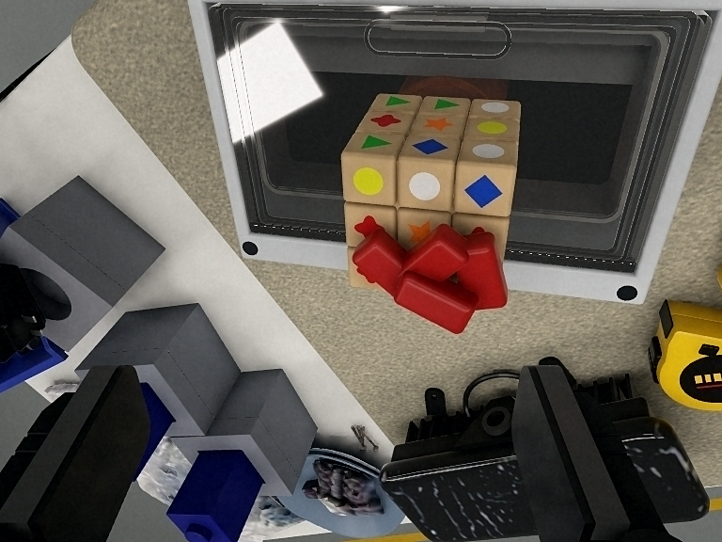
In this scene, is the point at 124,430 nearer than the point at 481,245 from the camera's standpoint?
Yes

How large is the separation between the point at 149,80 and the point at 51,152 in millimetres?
172

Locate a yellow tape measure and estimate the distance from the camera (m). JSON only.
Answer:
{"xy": [719, 345], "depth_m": 0.320}

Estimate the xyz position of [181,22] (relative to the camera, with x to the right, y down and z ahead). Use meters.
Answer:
(-0.101, -0.140, 0.318)

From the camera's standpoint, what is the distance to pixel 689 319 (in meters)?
0.330

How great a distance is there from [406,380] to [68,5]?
3.775 feet

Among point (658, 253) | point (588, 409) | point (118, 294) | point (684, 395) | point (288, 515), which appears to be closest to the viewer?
point (588, 409)

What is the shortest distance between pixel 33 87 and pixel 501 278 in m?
0.411

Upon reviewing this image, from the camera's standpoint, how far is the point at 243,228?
0.272 meters

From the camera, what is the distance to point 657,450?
1.118ft

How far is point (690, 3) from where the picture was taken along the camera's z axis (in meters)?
0.173

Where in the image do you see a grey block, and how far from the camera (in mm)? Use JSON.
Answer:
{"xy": [283, 447], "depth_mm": 536}

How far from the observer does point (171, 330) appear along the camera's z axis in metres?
0.500

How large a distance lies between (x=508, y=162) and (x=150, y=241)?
394 millimetres

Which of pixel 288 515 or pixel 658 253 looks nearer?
pixel 658 253

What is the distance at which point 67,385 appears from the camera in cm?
65.8

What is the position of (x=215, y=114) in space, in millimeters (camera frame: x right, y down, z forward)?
(-61, -66, 238)

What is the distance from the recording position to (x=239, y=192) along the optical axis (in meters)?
0.260

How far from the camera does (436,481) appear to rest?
41.7 cm
